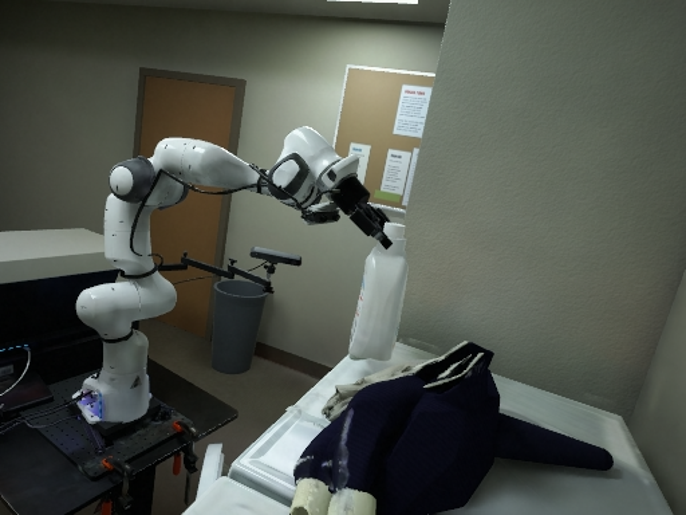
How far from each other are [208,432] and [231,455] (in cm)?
111.7

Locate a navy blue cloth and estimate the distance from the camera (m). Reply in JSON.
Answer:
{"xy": [453, 413], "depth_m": 0.645}

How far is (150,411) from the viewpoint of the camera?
121.4 cm

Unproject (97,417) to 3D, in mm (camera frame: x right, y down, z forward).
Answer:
(-676, 440, 1126)

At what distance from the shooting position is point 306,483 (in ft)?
1.848

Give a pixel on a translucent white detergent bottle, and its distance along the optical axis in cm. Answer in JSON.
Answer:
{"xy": [382, 335], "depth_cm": 86.6}

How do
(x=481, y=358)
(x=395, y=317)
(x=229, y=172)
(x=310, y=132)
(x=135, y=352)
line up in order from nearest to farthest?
(x=481, y=358) < (x=395, y=317) < (x=310, y=132) < (x=229, y=172) < (x=135, y=352)

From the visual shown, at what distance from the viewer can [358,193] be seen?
0.898 metres

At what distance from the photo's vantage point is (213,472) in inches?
40.07

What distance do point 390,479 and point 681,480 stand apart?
28.06 inches

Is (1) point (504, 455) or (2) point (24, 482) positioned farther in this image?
(2) point (24, 482)

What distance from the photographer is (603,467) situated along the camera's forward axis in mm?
756

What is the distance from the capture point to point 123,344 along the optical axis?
3.589 ft

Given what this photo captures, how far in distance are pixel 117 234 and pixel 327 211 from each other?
55.8 cm

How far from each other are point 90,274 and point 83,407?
0.437m

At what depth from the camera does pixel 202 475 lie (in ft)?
3.303

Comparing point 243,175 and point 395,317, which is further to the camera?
point 243,175

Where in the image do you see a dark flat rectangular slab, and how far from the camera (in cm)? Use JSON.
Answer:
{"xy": [38, 396], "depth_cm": 120.7}

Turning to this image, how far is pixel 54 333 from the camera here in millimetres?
1411

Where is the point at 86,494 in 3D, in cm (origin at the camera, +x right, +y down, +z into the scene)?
(-60.2, 55.5, 96.1)
